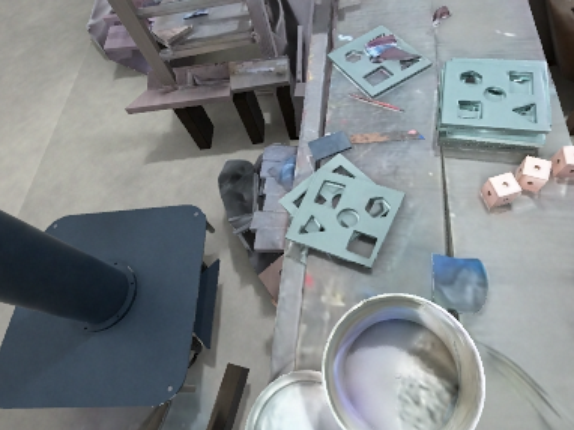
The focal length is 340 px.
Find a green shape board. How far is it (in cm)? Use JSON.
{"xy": [338, 59], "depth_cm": 61.1}
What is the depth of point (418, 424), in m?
0.317
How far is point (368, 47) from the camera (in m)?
0.603
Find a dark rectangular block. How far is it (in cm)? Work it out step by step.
Pixel: (326, 143)
Endpoints: (311, 152), (346, 139)
Apparent span = √((346 − 311)² + (152 − 139)²) = 37 px
Physical span ≈ 5.9 cm
Distance = focal length × physical span ÷ apparent span = 340 × 5.9 ÷ 37 = 54.2 cm
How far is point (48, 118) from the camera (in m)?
1.706
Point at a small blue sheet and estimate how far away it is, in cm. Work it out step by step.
Pixel: (471, 277)
Endpoints: (460, 258), (460, 314)
Apparent span = 314 − 258 = 56 px
Physical span ≈ 6.7 cm
Distance = focal length × physical span ÷ apparent span = 340 × 6.7 ÷ 56 = 40.7 cm
